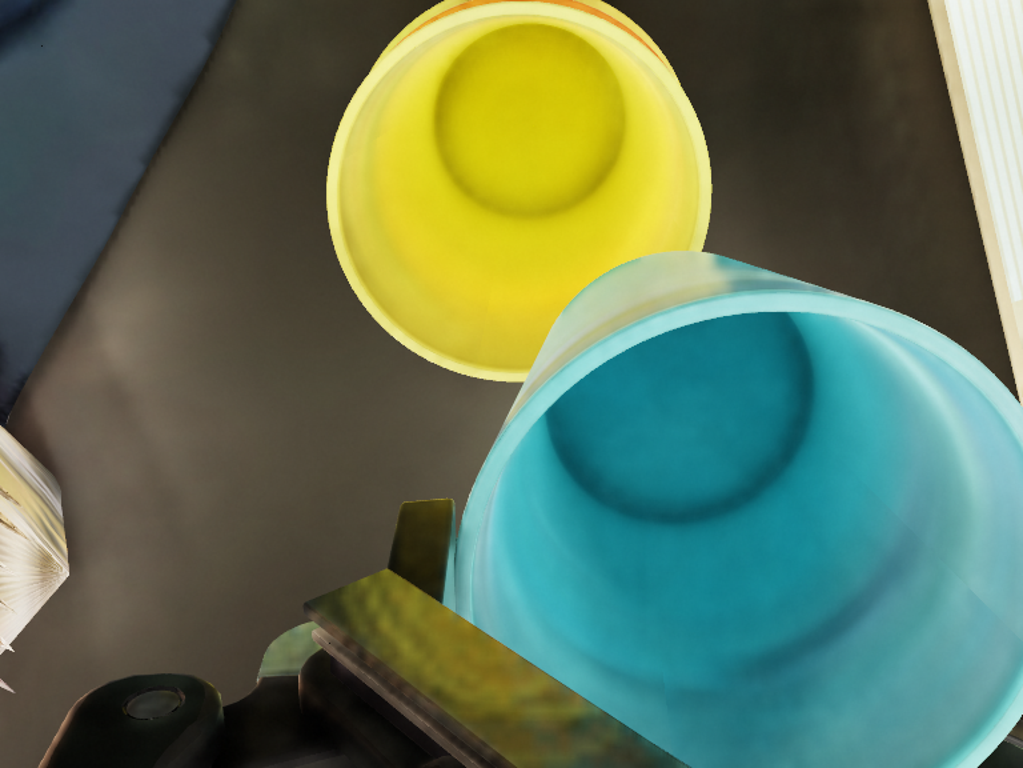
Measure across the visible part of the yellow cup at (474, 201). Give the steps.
Real span ≈ 7.8 cm
Edges: (354, 290), (663, 63)
Span in pixels = sqrt((663 - 354)^2 + (290 - 63)^2) = 383 px
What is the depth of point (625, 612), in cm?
20.5
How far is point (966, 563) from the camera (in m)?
0.17
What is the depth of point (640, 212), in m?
0.29
